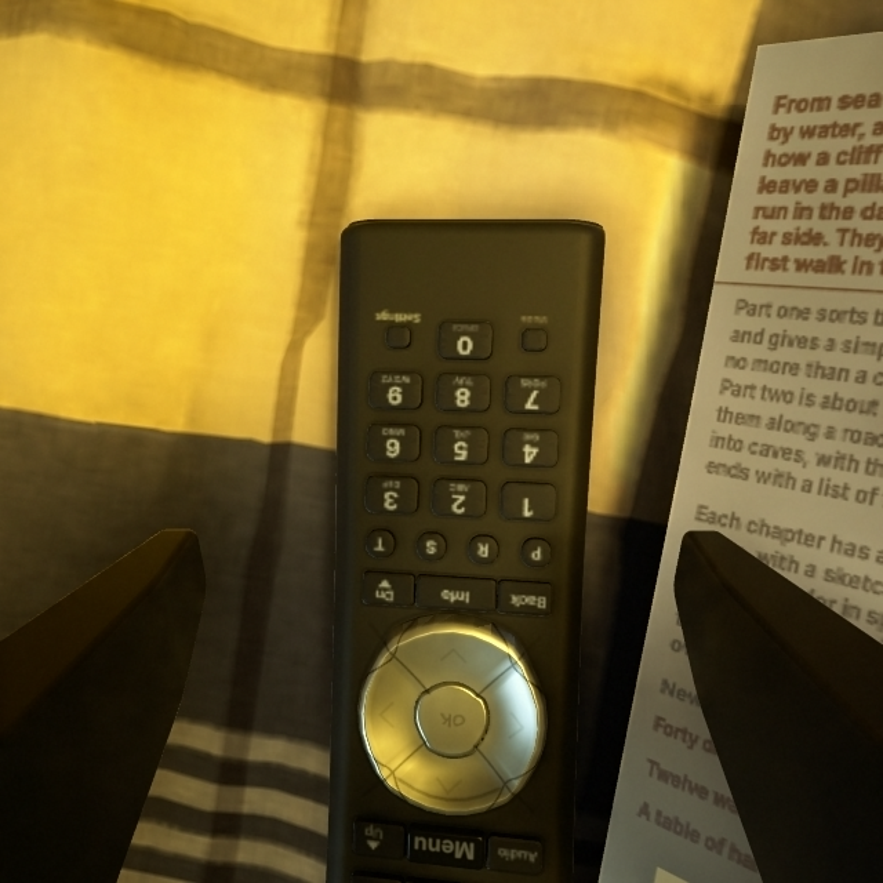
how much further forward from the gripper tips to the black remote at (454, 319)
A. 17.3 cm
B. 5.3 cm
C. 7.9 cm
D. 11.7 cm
B

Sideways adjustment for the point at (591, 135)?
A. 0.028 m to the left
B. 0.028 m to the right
B

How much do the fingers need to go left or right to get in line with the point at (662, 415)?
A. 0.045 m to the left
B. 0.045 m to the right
B

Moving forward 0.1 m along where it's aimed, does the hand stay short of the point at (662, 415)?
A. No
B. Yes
A

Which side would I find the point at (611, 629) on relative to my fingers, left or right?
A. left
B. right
B

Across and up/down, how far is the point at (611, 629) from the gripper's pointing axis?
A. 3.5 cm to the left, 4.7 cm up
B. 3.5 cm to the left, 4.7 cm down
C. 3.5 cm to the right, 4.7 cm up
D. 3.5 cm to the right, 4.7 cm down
D

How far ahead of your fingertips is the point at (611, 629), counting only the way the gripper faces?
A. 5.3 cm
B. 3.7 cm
B

